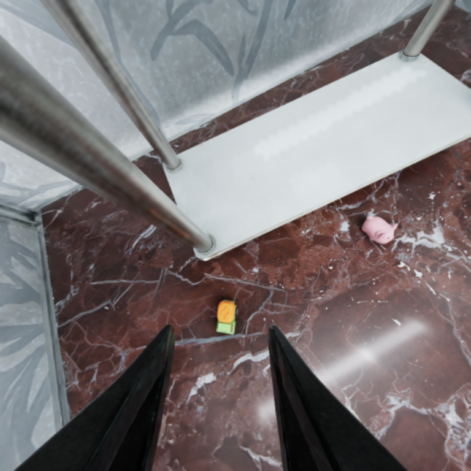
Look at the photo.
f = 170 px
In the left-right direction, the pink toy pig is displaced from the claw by 0.235 meters right.
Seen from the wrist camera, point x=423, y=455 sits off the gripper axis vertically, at 0.244 meters down.
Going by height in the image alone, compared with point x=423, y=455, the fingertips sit higher.
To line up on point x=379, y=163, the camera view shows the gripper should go up.
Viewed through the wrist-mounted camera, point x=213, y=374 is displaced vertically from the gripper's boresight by 0.212 meters down.
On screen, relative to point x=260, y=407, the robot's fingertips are higher.
